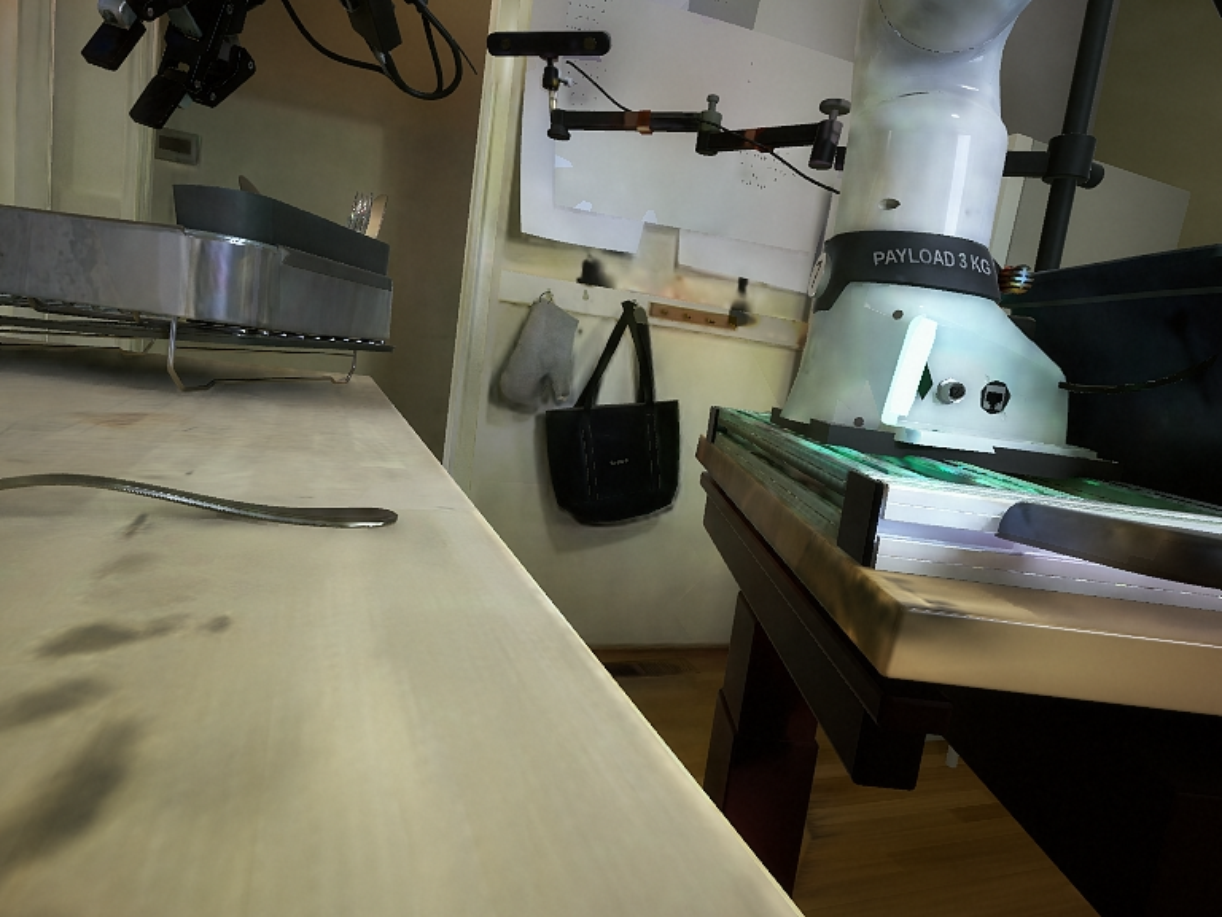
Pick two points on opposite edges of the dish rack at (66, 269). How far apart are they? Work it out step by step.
True size ≈ 12.0 cm
Opposite edges: (180, 389), (199, 230)
Size in pixels = √((199 − 180)² + (389 − 230)²) = 160 px
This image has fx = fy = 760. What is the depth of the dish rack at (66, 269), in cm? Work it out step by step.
Distance = focal length × true size / size in pixels = 760 × 12.0 / 160 = 57.0 cm
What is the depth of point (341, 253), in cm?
71.0
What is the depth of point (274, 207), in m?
0.593
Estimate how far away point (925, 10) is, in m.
0.505
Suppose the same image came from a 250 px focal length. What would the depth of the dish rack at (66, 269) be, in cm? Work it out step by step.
Distance = focal length × true size / size in pixels = 250 × 12.0 / 160 = 18.8 cm
